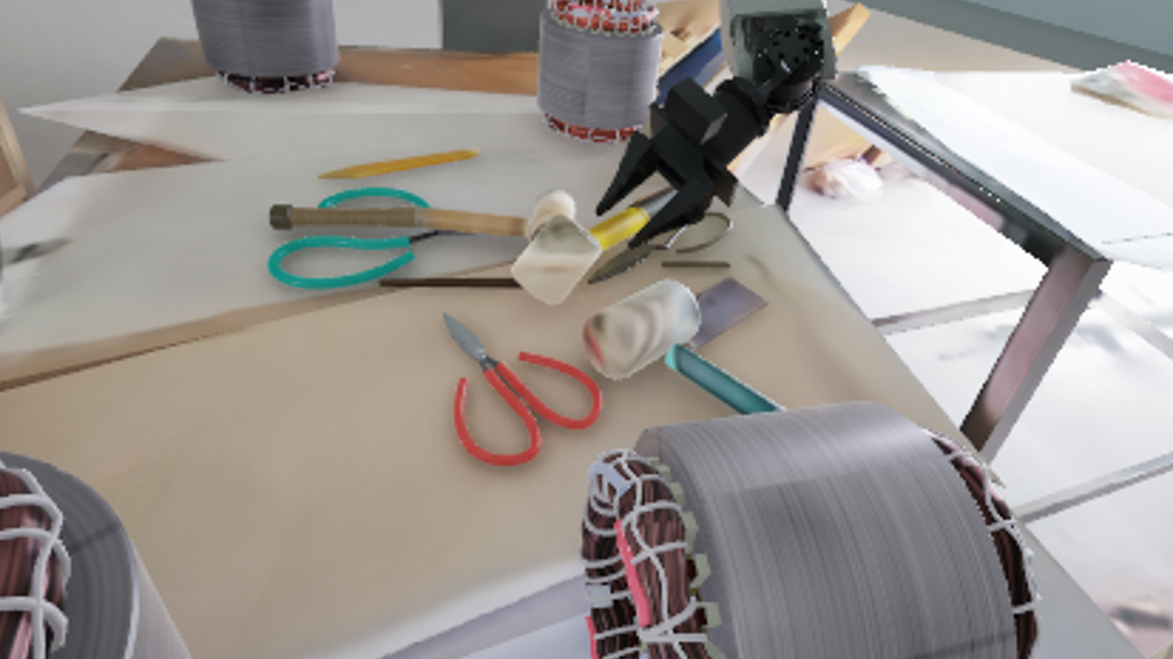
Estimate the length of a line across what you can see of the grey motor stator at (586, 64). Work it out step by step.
True size ≈ 13.7 cm
Edge pixels: (540, 62), (658, 69)
Apparent size = √((658 - 540)² + (69 - 62)²) = 118 px
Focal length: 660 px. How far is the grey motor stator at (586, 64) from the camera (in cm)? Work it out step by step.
Distance from the camera = focal length · true size / apparent size = 660 · 13.7 / 118 = 76.6 cm
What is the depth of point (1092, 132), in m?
1.165
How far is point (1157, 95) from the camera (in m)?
1.322
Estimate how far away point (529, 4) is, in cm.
117.9
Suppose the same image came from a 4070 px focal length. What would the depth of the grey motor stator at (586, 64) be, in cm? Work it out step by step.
Distance from the camera = focal length · true size / apparent size = 4070 · 13.7 / 118 = 472.5 cm
